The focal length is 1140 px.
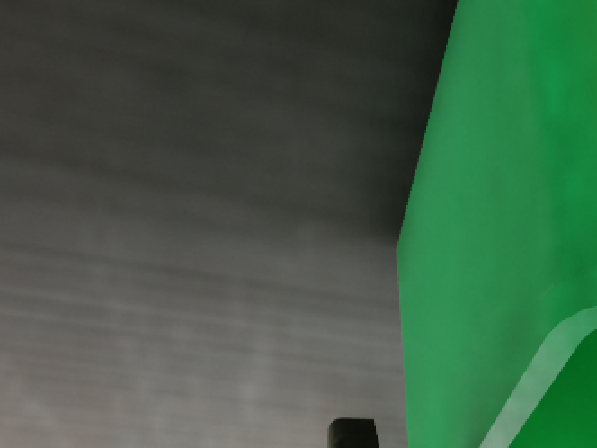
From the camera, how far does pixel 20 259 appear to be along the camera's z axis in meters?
0.260

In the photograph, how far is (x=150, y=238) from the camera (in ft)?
0.836

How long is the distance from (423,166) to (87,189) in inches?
2.71

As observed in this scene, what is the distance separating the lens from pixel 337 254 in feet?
0.876

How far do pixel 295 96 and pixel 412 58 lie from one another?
0.022m

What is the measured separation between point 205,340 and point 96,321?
32mm

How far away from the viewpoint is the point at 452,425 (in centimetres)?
18.6

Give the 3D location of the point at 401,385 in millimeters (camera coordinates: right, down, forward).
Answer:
(32, 50, 349)

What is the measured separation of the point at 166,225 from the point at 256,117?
46mm

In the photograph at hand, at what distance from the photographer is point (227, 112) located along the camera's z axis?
213 mm

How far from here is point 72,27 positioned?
188 mm

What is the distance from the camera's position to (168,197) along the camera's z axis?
0.784 feet

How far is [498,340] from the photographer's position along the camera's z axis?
0.496 ft

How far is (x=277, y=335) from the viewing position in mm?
308

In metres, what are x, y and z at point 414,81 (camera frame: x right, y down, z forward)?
(0.020, -0.025, 0.208)

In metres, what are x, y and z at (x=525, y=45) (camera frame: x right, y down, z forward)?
(0.027, -0.021, 0.139)
